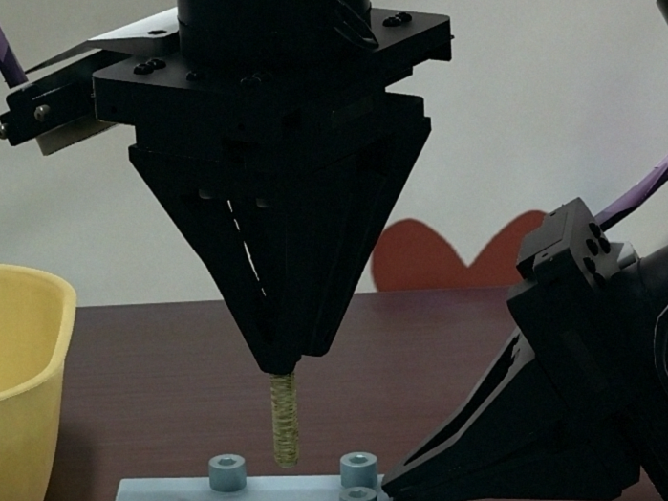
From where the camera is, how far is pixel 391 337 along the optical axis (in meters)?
1.105

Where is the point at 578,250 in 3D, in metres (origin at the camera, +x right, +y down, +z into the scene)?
(0.076, 0.000, 0.797)

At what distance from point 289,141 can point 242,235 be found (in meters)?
0.085

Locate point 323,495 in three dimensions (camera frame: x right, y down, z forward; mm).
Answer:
(-4, 82, 858)

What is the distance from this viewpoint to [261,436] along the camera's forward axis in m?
1.004

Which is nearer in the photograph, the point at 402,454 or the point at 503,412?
the point at 503,412

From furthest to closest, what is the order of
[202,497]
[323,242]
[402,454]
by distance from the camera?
[402,454] > [202,497] > [323,242]

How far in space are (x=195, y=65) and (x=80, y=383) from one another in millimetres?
342

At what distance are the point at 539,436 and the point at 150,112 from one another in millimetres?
177

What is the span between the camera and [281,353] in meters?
0.783

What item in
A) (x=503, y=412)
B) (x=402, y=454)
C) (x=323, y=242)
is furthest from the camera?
(x=402, y=454)

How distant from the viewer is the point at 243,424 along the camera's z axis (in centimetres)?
101.7

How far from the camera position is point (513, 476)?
2.676 feet

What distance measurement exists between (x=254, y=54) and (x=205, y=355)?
14.58 inches

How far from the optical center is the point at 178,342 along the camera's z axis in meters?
1.108

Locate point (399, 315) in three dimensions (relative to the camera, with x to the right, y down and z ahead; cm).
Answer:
(2.9, 2.8, 113.3)

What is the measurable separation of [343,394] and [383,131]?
0.301 m

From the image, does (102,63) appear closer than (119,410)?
Yes

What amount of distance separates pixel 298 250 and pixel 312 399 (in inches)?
11.47

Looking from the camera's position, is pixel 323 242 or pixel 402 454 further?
pixel 402 454

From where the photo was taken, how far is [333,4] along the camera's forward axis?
0.739m

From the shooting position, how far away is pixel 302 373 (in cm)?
106.8

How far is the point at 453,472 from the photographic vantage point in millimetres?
825
